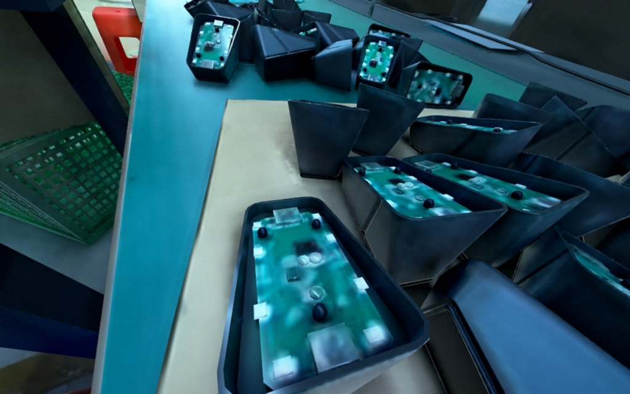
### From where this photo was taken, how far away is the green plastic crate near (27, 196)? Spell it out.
Five hundred ninety-eight millimetres

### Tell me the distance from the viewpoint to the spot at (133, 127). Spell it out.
One hundred forty-six millimetres

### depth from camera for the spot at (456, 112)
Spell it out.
Two hundred twenty-seven millimetres

